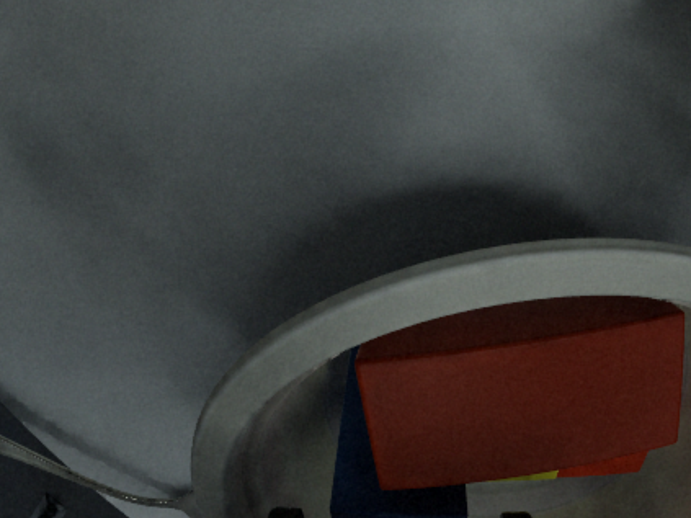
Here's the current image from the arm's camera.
(1) Along the viewing direction, how far away is the silver utensil @ (187, 504), in millimeters?
Solution: ~209 millimeters
(2) Where along the depth axis is the surface at (593, 373), counting from the camera, in millimeters?
Solution: ~78 millimeters
(3) How much farther away does the surface at (229, 172) sit than the surface at (577, 301), in millimeters?
Solution: ~42 millimeters
(4) is the surface at (534, 469) behind the surface at (249, 308) depth-wise
Solution: No
(5) Which object has the greater depth, the surface at (249, 335) or the surface at (521, 432)?
Solution: The surface at (249, 335)
(6) Determine the distance from the silver utensil @ (187, 504) to the surface at (521, 432). [millimeters]
Solution: ~184 millimeters
